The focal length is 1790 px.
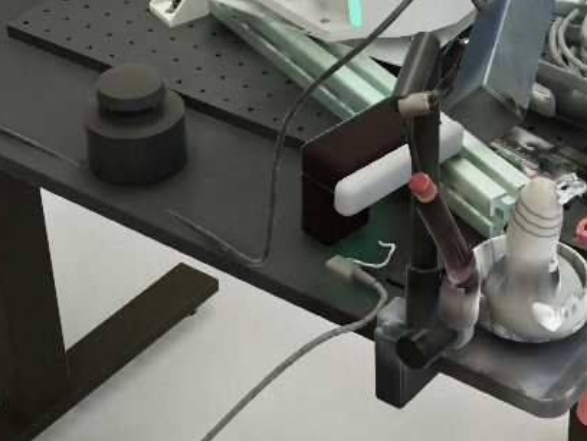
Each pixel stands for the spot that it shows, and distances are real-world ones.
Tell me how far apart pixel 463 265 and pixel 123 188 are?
362mm

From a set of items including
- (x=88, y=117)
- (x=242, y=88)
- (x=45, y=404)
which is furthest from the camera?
(x=45, y=404)

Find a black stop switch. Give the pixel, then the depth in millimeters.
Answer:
[123,130], 1372 millimeters

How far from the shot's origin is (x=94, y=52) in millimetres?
1537

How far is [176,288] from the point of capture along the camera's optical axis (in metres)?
2.368

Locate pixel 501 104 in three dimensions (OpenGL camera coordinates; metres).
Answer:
(0.111, 0.062, -0.951)

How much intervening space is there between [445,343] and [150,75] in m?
0.356

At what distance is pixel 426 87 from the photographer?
43.66 inches

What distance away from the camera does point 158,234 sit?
1.355 meters

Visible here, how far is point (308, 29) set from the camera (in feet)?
4.746

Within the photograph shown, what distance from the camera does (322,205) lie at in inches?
50.85

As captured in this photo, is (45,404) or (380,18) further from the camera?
(45,404)

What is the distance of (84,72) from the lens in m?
1.534

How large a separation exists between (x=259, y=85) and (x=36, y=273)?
0.689 meters

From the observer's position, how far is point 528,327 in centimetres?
119.9

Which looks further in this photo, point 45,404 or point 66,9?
point 45,404

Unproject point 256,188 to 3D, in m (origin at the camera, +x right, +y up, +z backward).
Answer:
(-0.028, 0.025, -1.386)

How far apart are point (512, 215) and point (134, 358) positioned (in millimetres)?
1170
